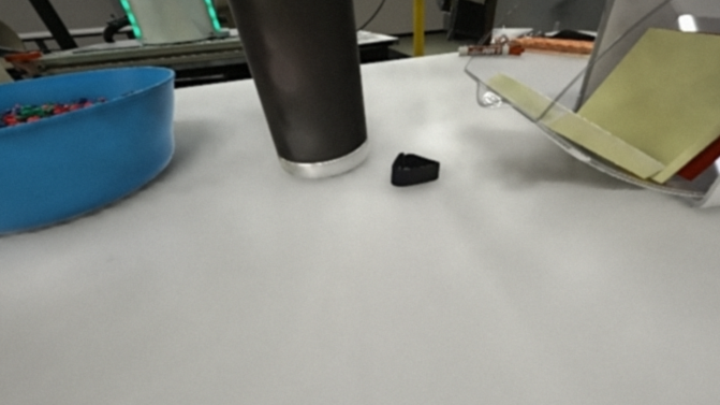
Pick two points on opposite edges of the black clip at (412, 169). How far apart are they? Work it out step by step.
True span ≈ 3.2 cm
Opposite edges: (391, 169), (439, 169)
Apparent span = 439 − 391 = 48 px
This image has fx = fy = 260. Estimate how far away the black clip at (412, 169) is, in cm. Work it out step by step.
Depth = focal length × true span ÷ apparent span = 260 × 3.2 ÷ 48 = 17.3 cm
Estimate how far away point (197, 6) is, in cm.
55.0
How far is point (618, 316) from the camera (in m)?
0.101
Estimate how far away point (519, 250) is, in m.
0.129
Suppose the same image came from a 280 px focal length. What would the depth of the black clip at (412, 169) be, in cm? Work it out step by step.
Depth = focal length × true span ÷ apparent span = 280 × 3.2 ÷ 48 = 18.7 cm
